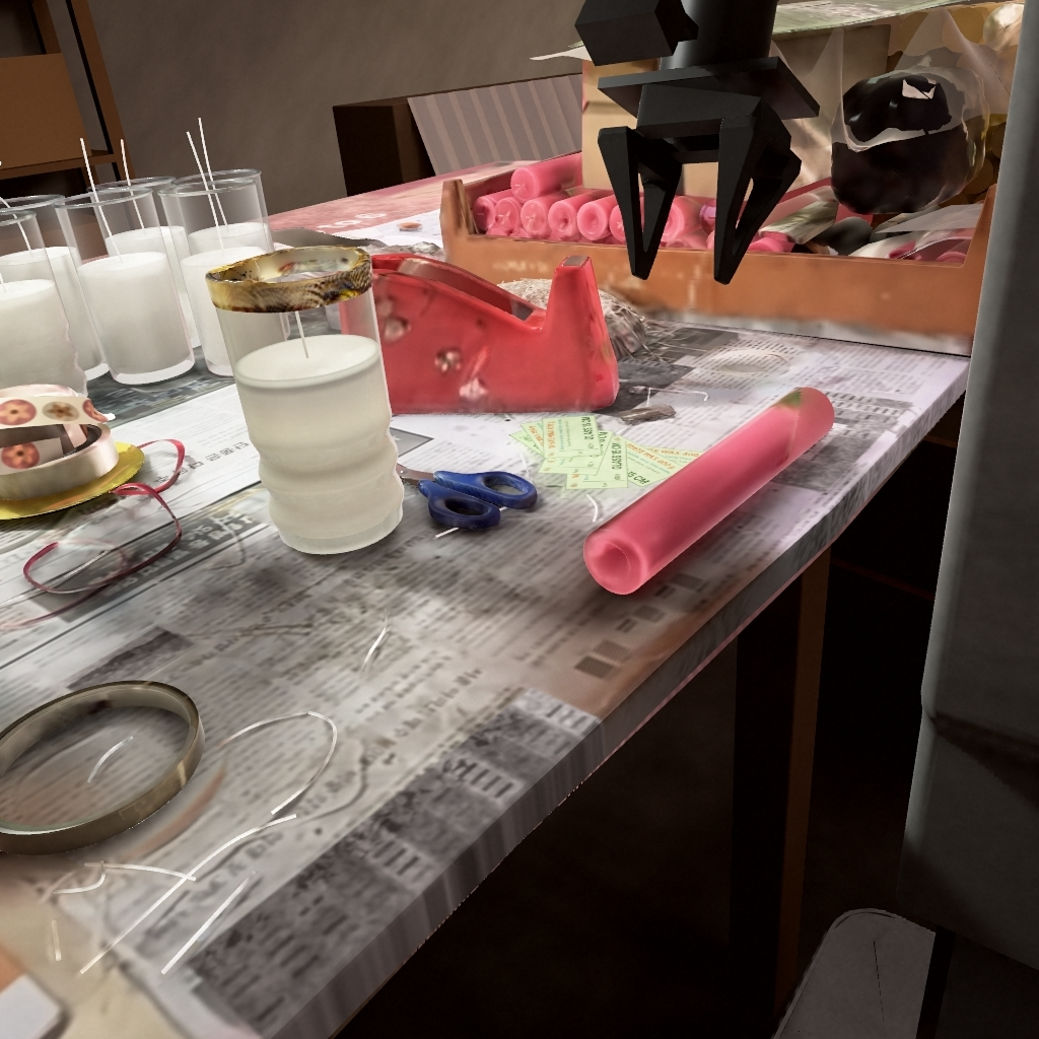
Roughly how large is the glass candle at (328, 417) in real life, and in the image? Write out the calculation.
True size ≈ 16.8 cm
Endpoints: (283, 249), (363, 546)
Apparent size = √((363 - 283)² + (546 - 249)²) = 308 px
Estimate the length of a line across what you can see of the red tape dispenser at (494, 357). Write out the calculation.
True size ≈ 9.8 cm
Endpoints: (494, 284), (494, 412)
Apparent size = 412 - 284 = 128 px
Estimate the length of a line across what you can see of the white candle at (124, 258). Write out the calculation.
True size ≈ 7.6 cm
Endpoints: (78, 275), (165, 244)
Apparent size = √((165 - 78)² + (275 - 244)²) = 92 px
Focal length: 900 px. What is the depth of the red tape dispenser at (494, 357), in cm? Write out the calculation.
Distance from the camera = focal length · true size / apparent size = 900 · 9.8 / 128 = 68.9 cm
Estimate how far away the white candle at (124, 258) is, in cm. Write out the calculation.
Distance from the camera = focal length · true size / apparent size = 900 · 7.6 / 92 = 74.3 cm
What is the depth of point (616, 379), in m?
0.668
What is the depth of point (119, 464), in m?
0.624
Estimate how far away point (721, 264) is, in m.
0.480
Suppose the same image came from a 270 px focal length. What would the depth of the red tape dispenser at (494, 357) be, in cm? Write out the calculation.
Distance from the camera = focal length · true size / apparent size = 270 · 9.8 / 128 = 20.7 cm
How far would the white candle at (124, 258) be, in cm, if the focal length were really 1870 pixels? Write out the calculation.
Distance from the camera = focal length · true size / apparent size = 1870 · 7.6 / 92 = 154.5 cm
